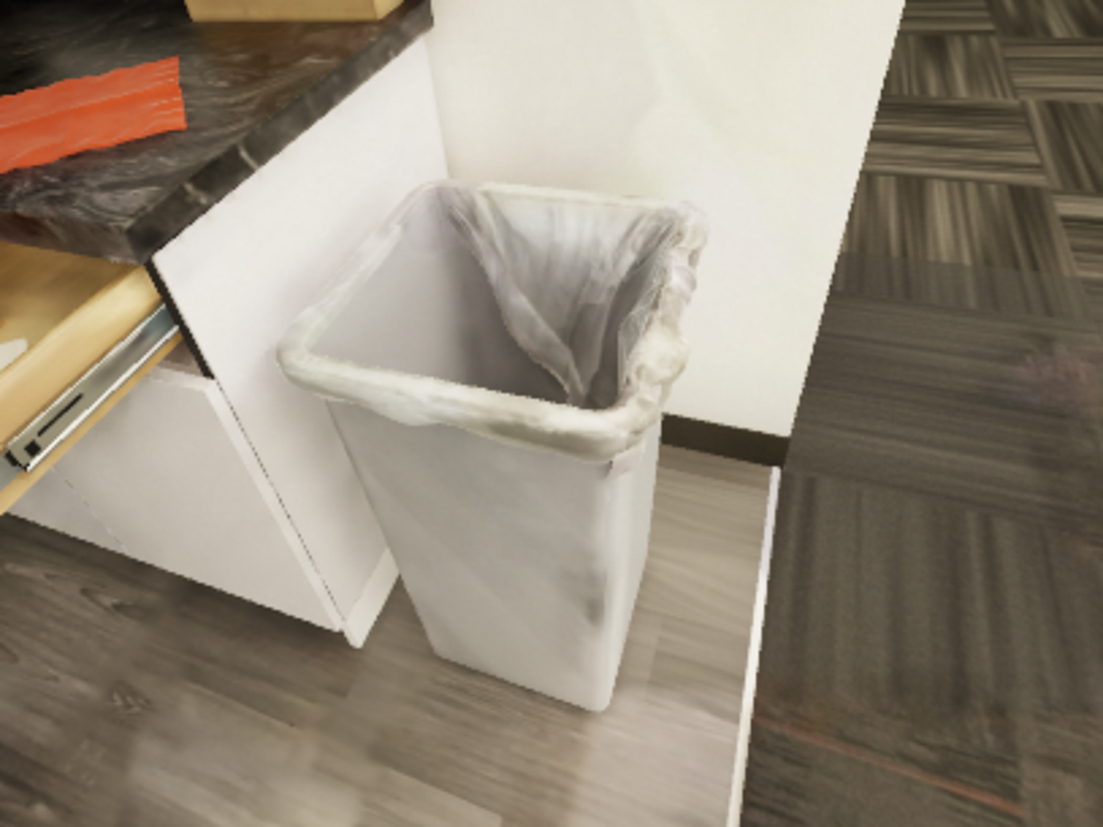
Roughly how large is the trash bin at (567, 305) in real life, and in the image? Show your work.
Real size ≈ 66.5 cm
Edges: (422, 628), (518, 184)
Size in pixels = √((518 − 422)² + (628 − 184)²) = 454 px
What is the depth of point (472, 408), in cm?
60.7
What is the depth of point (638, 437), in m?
0.582
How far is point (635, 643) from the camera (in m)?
1.139
